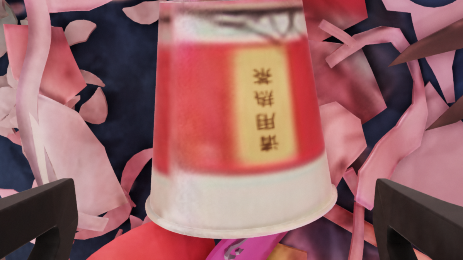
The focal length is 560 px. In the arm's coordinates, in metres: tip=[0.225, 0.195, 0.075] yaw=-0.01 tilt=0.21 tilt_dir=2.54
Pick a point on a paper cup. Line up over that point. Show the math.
Paper cup: pixel (263, 174)
Spot straight below the gripper: (250, 147)
Offset right in the picture ≈ 0.005 m
Offset up in the picture ≈ -0.010 m
Picture right, in the arm's axes = (cos(yaw), sin(yaw)) = (cos(-0.01), sin(-0.01)) = (1.000, -0.010)
Picture up, in the arm's axes = (-sin(yaw), cos(yaw)) = (0.010, 1.000)
Move = offset right × picture right + offset up × picture up = 0.005 × (1.000, -0.010) + (-0.010) × (0.010, 1.000) = (0.005, -0.010) m
Goal = tip + move = (0.225, 0.195) + (0.005, -0.010) = (0.230, 0.185) m
Length of the move = √(0.005² + (-0.010)²) = 0.011 m
Lined up before moving (within 0.02 m)? 0.011 < 0.02, so yes
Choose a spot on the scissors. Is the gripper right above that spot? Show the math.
Scissors: pixel (451, 34)
Spot straight below the gripper: (250, 147)
Offset right in the picture ≈ 0.075 m
Offset up in the picture ≈ 0.032 m
Picture right, in the arm's axes = (cos(yaw), sin(yaw)) = (cos(-0.01), sin(-0.01)) = (1.000, -0.010)
Picture up, in the arm's axes = (-sin(yaw), cos(yaw)) = (0.010, 1.000)
Move = offset right × picture right + offset up × picture up = 0.075 × (1.000, -0.010) + 0.032 × (0.010, 1.000) = (0.075, 0.031) m
Goal = tip + move = (0.225, 0.195) + (0.075, 0.031) = (0.300, 0.226) m
Length of the move = √(0.075² + 0.031²) = 0.081 m
Lined up (within 0.02 m)? 0.081 ≥ 0.02, so no
